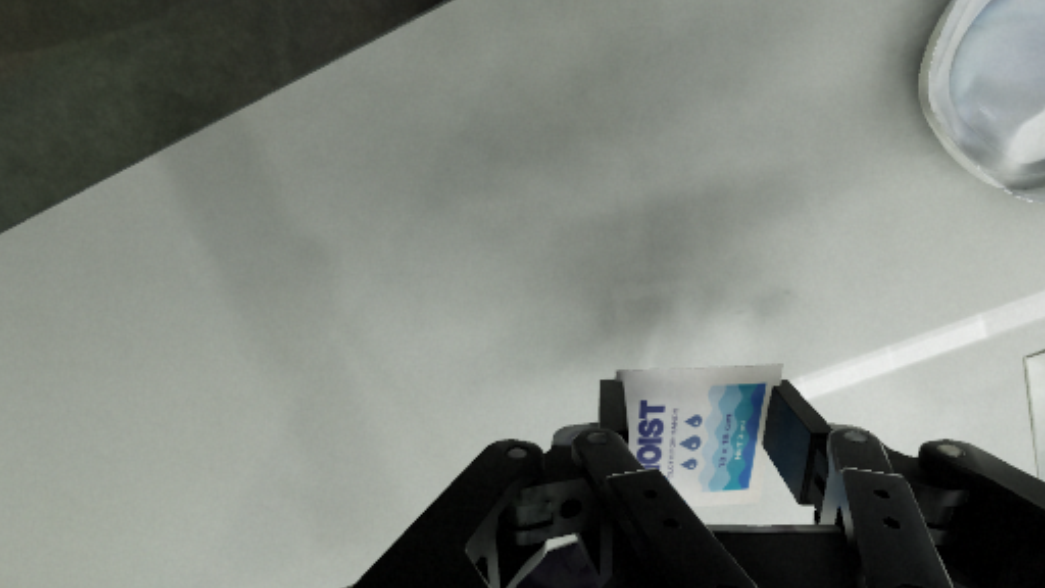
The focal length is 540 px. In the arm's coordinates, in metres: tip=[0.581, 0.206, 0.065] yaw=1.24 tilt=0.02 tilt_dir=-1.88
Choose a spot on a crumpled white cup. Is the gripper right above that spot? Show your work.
Crumpled white cup: at (1039, 105)
Where the gripper would land: (669, 351)
Offset right in the picture ≈ 0.111 m
Offset up in the picture ≈ 0.092 m
Picture right, in the arm's axes = (cos(yaw), sin(yaw)) = (cos(1.24), sin(1.24)) = (0.325, 0.946)
Picture up, in the arm's axes = (-sin(yaw), cos(yaw)) = (-0.946, 0.325)
Move = offset right × picture right + offset up × picture up = 0.111 × (0.325, 0.946) + 0.092 × (-0.946, 0.325) = (-0.051, 0.135) m
Target = tip + move = (0.581, 0.206) + (-0.051, 0.135) = (0.530, 0.341) m
Length of the move = √((-0.051)² + 0.135²) = 0.144 m
Lined up (within 0.02 m)? 0.144 ≥ 0.02, so no
